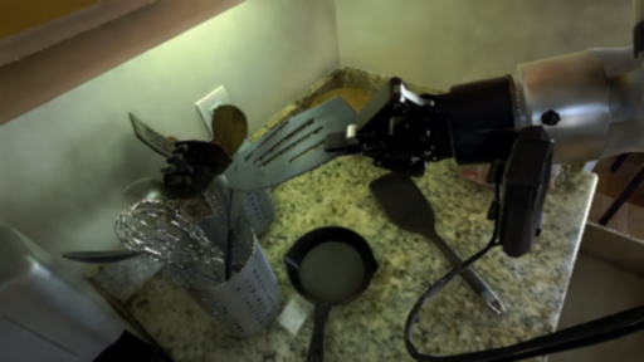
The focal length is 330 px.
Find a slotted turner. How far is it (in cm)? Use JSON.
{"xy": [278, 174], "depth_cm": 36.5}
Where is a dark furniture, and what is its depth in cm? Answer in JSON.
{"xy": [615, 204], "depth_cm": 151.0}
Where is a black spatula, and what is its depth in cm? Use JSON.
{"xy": [419, 214], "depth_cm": 67.1}
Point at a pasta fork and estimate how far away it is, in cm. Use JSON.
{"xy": [186, 185], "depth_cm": 47.4}
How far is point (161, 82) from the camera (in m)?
0.540
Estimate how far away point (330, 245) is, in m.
0.642
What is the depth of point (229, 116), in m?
0.617
